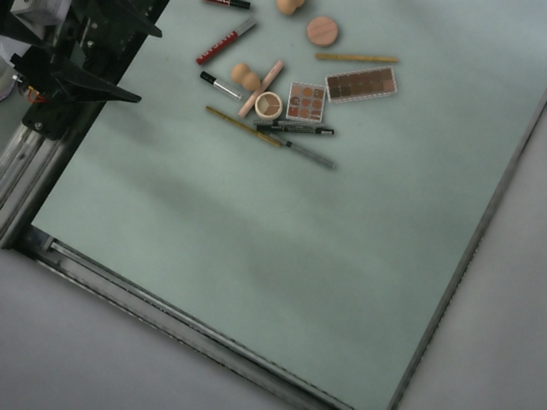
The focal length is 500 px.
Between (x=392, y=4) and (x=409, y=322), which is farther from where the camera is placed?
(x=392, y=4)

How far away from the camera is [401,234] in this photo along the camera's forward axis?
90.6cm

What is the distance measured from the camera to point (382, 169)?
922mm

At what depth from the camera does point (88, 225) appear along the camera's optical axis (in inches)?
35.65

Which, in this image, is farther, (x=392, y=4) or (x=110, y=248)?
(x=392, y=4)

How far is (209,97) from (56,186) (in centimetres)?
32.3

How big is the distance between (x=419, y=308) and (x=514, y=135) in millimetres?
366

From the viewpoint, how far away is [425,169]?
0.92m

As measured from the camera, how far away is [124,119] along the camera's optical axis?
36.69 inches

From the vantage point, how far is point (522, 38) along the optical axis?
0.96 m

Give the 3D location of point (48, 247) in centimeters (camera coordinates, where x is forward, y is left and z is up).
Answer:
(92.3, 41.1, -7.8)

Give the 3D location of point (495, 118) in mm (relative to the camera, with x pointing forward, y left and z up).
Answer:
(936, -411, 160)

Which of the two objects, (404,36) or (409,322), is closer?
(409,322)

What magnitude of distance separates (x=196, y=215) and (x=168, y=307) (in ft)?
0.57

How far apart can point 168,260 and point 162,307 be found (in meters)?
0.09

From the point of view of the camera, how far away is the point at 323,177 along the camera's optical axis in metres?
0.92

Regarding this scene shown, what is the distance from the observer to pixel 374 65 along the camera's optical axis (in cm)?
94.8

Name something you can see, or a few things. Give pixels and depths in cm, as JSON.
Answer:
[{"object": "small square palette", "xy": [302, 102], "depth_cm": 92.6}, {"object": "brown eyeshadow palette", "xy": [347, 86], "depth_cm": 92.9}, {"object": "beige makeup sponge", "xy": [253, 82], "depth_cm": 91.1}, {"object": "gold pencil", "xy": [336, 57], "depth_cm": 94.3}]
